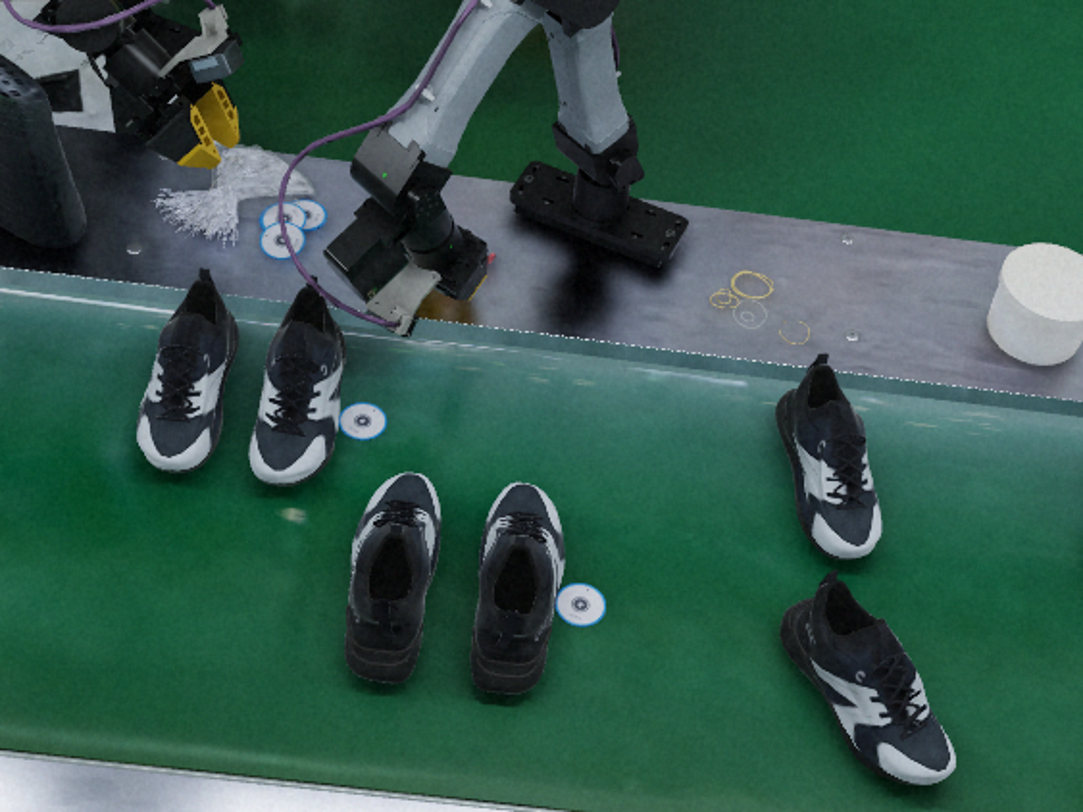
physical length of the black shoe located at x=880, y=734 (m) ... 0.20
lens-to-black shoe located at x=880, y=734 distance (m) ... 1.56
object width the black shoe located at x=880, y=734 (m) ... 0.09
